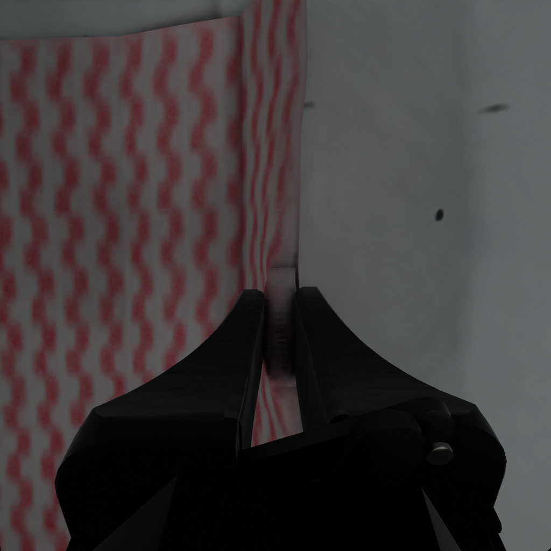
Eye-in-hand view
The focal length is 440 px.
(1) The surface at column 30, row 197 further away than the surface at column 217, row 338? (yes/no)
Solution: yes
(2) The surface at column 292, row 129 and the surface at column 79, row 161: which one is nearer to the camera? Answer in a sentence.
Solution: Weighing the surface at column 292, row 129 against the surface at column 79, row 161 for camera distance, the nearer is the surface at column 292, row 129.
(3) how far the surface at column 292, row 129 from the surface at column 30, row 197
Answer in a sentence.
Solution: A string stretched from the surface at column 292, row 129 to the surface at column 30, row 197 would measure 4.9 in.
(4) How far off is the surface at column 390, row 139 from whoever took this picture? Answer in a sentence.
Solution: From the lens, the surface at column 390, row 139 is about 7.5 in away.
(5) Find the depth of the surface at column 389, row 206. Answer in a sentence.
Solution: The distance from the camera to the surface at column 389, row 206 comes out to 7.6 in.
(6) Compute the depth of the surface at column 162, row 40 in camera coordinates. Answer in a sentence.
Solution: The surface at column 162, row 40 sits 7.2 in from the camera.
